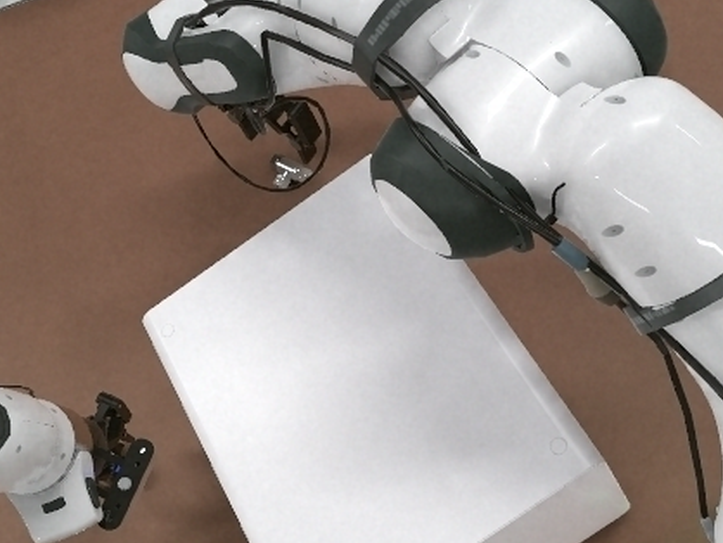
Seen from the camera, of pixel x=21, y=291 and pixel x=533, y=407 the further one is pixel x=21, y=291.
The 3D distance between pixel x=620, y=291 and pixel x=410, y=408 comes to 26.1 centimetres.
In this image, the depth of pixel x=263, y=403 is roughly 80.4 centimetres.
The estimated distance from pixel x=353, y=147 to pixel x=249, y=433 is 52.5 centimetres.
In the comparison between pixel x=353, y=147 and pixel x=620, y=291, the closer to the camera is pixel x=620, y=291.
